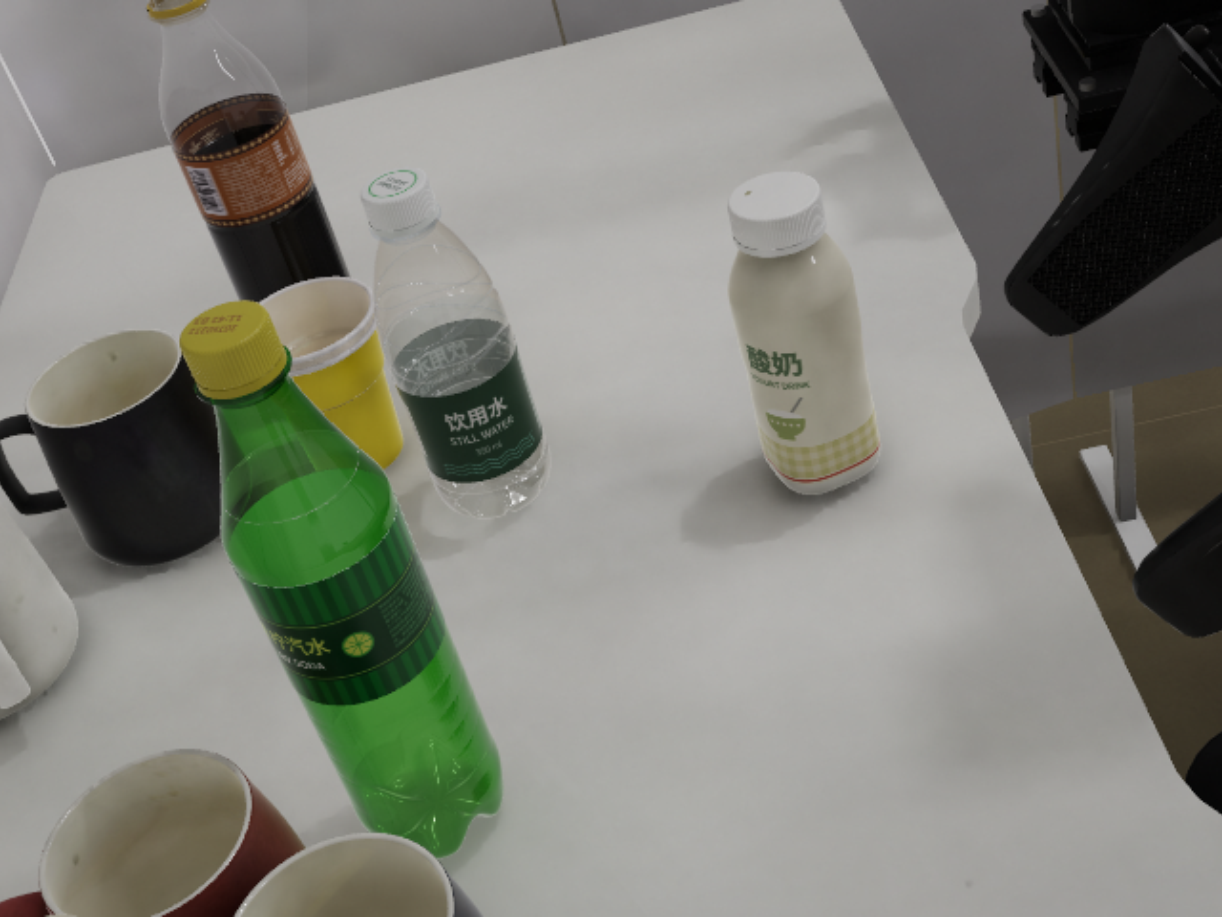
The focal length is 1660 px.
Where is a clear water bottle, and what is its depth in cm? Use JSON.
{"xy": [424, 341], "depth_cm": 74.2}
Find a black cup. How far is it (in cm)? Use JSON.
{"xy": [113, 400], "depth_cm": 88.0}
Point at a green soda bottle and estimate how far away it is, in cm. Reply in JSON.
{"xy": [409, 725], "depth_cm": 60.5}
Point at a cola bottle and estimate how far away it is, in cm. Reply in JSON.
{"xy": [220, 130], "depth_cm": 82.5}
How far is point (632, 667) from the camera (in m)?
0.715
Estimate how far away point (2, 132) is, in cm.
118.5
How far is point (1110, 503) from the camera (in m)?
1.787
